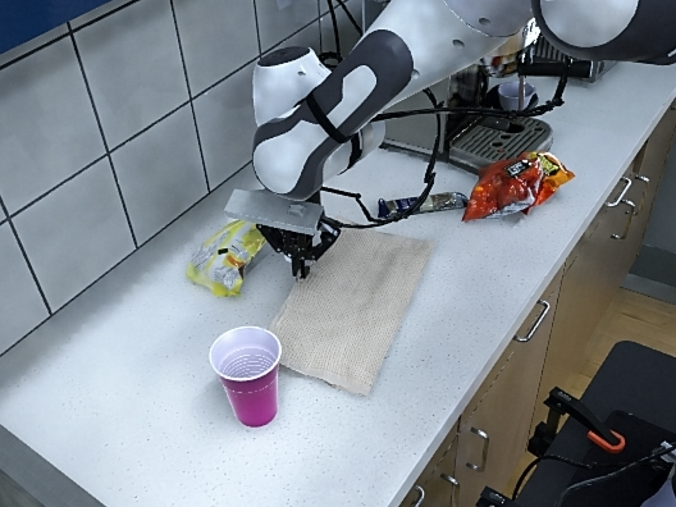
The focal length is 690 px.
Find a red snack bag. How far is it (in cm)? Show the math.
Location: (505, 182)
Edges: (496, 162), (505, 214)
Apparent span = √((505 − 496)² + (214 − 162)²) = 53 px
True span ≈ 9.3 cm
Distance from the camera = focal length × true span / apparent span = 690 × 9.3 / 53 = 121.1 cm
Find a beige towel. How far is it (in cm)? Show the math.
Location: (360, 306)
Edges: (296, 275), (400, 322)
Apparent span = √((400 − 296)² + (322 − 275)²) = 114 px
True span ≈ 17.2 cm
Distance from the camera = focal length × true span / apparent span = 690 × 17.2 / 114 = 104.1 cm
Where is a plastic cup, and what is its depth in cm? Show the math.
Location: (249, 392)
Edges: (245, 326), (245, 425)
Apparent span = 425 − 326 = 99 px
True span ≈ 13.2 cm
Distance from the camera = focal length × true span / apparent span = 690 × 13.2 / 99 = 92.0 cm
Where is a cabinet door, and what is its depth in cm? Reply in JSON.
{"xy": [595, 263], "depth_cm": 158.8}
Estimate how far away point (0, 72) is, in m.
0.934
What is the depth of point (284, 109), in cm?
86.4
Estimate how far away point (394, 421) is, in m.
0.900
